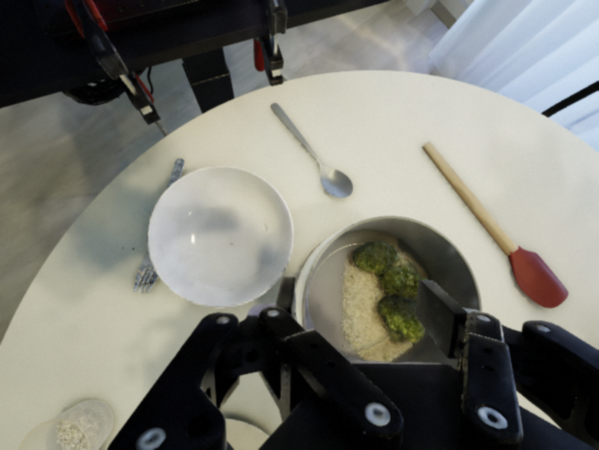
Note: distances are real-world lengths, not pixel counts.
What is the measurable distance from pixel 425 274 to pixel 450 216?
0.116m

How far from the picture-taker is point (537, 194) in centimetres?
48.6

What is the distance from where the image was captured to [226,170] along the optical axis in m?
0.382

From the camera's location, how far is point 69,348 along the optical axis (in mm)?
376

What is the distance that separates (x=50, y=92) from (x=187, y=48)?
172 millimetres

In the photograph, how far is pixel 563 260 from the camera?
47.5cm

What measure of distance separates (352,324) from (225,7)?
45.1 centimetres

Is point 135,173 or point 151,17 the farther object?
point 135,173

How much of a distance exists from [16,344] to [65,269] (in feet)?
0.345

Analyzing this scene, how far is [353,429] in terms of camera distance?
65mm

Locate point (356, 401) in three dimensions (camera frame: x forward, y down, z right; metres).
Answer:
(0.068, 0.041, 0.013)

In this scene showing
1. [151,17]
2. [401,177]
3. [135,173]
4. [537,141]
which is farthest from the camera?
[537,141]

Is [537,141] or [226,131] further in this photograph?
[537,141]

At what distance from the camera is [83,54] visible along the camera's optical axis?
34.8 centimetres

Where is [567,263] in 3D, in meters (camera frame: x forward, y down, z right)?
(0.474, 0.063, 0.435)

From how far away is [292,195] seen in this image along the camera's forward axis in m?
0.438

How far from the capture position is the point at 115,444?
0.062 meters

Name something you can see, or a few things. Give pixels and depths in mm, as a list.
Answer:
- white bowl (204,234): 407 mm
- broccoli floret (381,252): 390 mm
- clear cup (95,423): 334 mm
- spatula (527,264): 452 mm
- silver spoon (333,183): 445 mm
